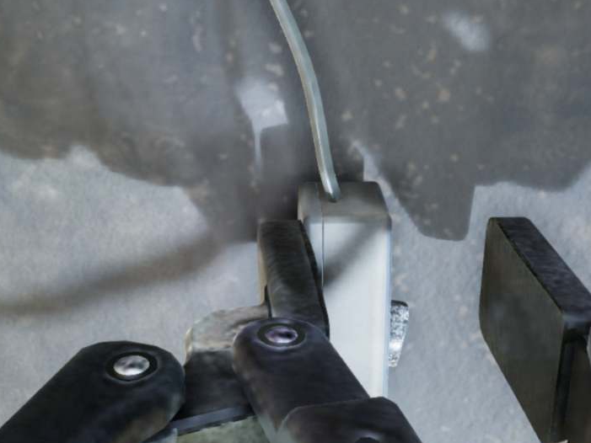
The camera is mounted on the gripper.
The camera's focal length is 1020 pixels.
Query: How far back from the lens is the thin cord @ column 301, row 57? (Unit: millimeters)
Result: 164 millimeters.
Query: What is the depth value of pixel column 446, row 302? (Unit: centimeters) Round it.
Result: 20 centimeters.
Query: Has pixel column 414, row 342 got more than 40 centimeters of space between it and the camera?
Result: Nope.
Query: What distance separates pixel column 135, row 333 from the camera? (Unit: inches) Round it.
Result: 8 inches.
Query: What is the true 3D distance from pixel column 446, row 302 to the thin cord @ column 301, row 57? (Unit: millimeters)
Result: 62 millimeters.
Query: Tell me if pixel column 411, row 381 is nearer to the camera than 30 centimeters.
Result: Yep.
